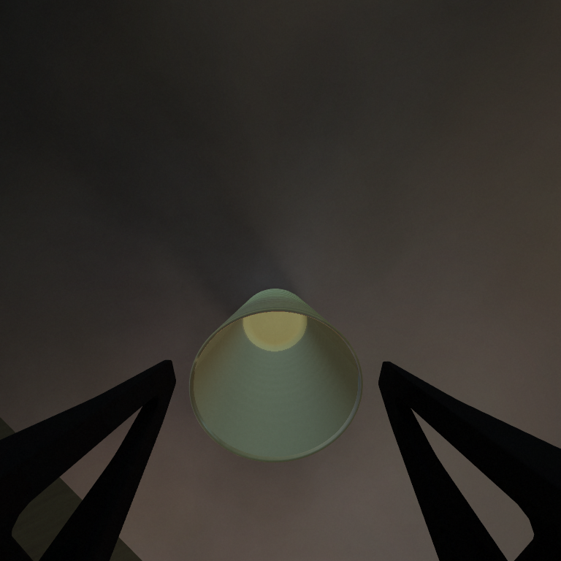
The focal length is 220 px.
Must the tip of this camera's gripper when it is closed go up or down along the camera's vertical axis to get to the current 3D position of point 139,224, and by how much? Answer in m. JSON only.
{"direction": "up", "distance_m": 0.083}

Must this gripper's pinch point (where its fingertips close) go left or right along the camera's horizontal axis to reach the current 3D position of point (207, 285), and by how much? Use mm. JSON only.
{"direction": "left", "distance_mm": 55}

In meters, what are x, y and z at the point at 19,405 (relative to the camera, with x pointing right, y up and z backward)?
(-0.218, -0.104, -0.186)

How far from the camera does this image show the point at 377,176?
0.160 metres

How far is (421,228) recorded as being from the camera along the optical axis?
0.168 m

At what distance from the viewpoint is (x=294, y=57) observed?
0.144 meters

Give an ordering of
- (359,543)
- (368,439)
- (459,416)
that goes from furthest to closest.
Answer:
(359,543)
(368,439)
(459,416)

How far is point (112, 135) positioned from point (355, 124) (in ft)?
0.536

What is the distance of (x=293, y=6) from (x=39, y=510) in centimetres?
204.7

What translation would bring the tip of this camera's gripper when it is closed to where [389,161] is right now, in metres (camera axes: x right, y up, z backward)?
(0.079, 0.127, -0.054)

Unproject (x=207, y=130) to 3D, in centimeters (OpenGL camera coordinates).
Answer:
(-4.9, 10.1, -15.1)

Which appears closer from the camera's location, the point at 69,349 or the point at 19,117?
the point at 19,117

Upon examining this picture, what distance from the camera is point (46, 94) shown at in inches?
5.65

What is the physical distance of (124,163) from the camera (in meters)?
0.153

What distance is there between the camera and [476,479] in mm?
218

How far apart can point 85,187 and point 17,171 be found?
4.4 cm

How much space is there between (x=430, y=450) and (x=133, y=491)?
4.16 inches

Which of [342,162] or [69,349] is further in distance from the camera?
[69,349]

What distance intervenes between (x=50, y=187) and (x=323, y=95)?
7.74 inches

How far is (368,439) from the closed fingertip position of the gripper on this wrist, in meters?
0.165

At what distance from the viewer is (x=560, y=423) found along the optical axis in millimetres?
208

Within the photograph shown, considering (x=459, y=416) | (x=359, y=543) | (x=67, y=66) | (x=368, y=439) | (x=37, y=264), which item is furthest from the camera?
(x=359, y=543)

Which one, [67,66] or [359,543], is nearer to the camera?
[67,66]

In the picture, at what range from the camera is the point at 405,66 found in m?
0.147

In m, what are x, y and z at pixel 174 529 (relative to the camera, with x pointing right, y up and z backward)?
(-0.104, -0.244, -0.218)

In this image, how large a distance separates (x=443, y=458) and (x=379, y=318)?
0.523 ft

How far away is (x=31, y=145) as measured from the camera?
0.488ft
